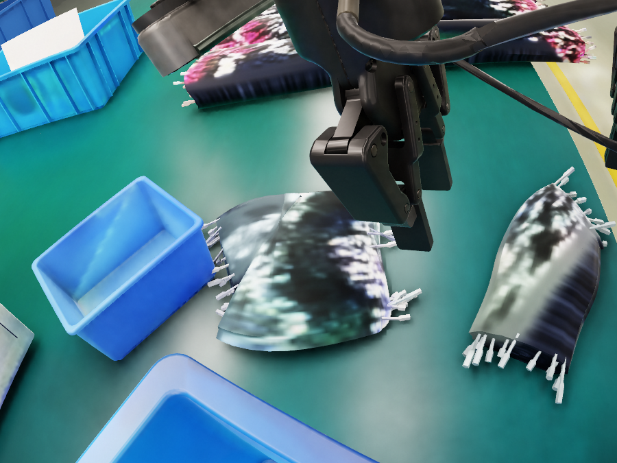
Q: Depth reading at the small blue bin @ <110, 286>? Reply in plain English.
A: Its depth is about 420 millimetres.
Q: Depth estimate for the spot at <344, 394>, please. Reply in plain English.
A: I'd say 320 millimetres.
Q: distance camera the blue tray @ <62, 68>
Reply in plain English.
A: The depth is 652 millimetres.
Q: how much farther is the spot at <11, 136> compared to the spot at <607, 306>
Reply in plain English.
A: The gap is 437 millimetres.
